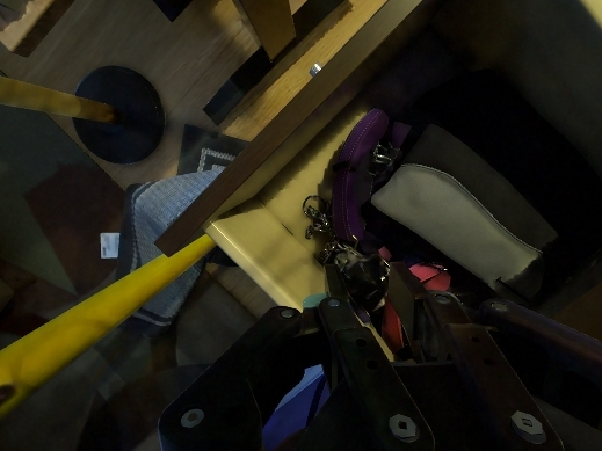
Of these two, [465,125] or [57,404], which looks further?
[57,404]

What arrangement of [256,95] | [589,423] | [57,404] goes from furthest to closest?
[57,404]
[256,95]
[589,423]

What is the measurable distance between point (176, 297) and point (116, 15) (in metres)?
1.034

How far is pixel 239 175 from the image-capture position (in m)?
0.215

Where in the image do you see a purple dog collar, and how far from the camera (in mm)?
(345,202), 338 mm

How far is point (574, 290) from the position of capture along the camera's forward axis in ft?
1.107

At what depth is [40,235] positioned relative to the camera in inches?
50.27

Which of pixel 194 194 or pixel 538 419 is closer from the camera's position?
pixel 538 419

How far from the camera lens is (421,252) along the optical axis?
0.358 metres

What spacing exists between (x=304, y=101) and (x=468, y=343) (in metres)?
0.166

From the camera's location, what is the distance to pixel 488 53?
0.994ft

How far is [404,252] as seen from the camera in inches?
14.26

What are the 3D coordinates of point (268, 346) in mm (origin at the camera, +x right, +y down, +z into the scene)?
(-10, 37, 98)

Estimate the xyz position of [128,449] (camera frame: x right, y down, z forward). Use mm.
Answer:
(-804, 1039, 1478)

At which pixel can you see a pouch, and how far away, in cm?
[476, 187], 31.5 cm

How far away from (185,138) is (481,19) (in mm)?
1054

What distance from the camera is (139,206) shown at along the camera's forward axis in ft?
3.550

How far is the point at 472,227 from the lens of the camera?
11.98 inches

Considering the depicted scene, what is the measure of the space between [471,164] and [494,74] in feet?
0.300
